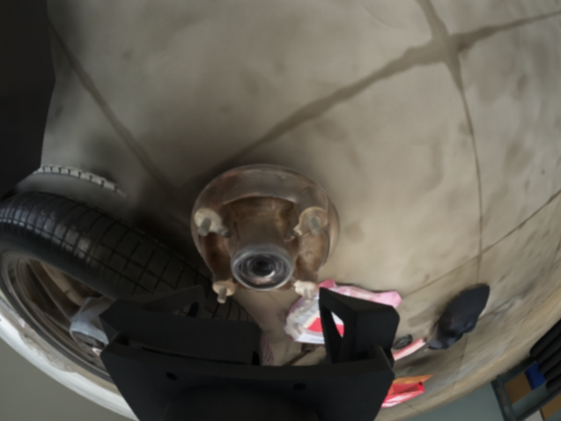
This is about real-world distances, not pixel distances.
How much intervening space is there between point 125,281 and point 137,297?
0.104 m

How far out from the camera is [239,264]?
0.171 m

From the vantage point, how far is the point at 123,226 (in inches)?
8.06

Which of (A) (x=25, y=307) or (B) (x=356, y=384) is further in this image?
(A) (x=25, y=307)

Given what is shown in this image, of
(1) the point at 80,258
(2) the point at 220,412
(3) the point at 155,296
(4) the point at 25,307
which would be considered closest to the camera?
(2) the point at 220,412

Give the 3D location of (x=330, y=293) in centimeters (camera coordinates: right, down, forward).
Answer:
(2.9, 4.8, 13.1)

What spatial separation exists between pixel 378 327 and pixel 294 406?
48 mm

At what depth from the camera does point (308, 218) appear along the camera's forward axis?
0.547 feet

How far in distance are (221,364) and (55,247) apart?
211 mm

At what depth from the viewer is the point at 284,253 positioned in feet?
0.556

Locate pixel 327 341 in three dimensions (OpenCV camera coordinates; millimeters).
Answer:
(28, 79, 130)

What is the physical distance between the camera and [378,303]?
9.8cm

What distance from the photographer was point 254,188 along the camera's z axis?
0.172m

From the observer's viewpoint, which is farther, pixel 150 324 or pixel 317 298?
pixel 317 298

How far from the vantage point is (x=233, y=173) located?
0.177 m

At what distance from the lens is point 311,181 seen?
0.182 metres

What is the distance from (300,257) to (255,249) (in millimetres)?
66
